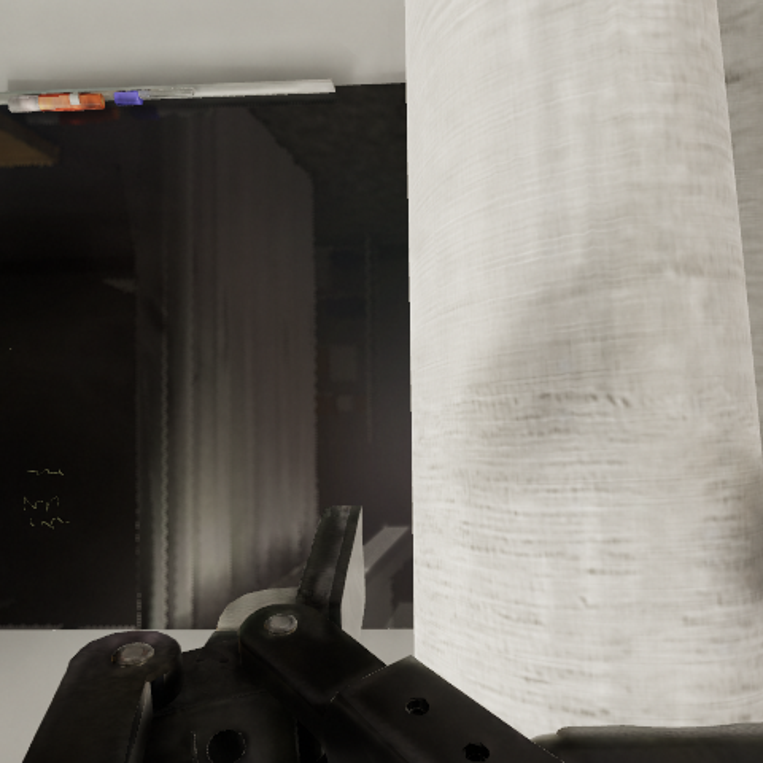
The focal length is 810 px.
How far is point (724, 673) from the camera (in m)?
0.145
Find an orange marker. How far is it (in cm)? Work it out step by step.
Position in the image: (96, 99)
Edge pixels: (8, 104), (104, 100)
Size in the image = √((104 - 8)² + (104 - 100)²) = 96 px
Physical size ≈ 16.7 cm
Depth = focal length × physical size / size in the image = 810 × 16.7 / 96 = 140.9 cm
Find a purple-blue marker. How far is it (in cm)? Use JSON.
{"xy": [132, 97], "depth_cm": 132.7}
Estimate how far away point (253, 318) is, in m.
1.334
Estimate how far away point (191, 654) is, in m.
0.113
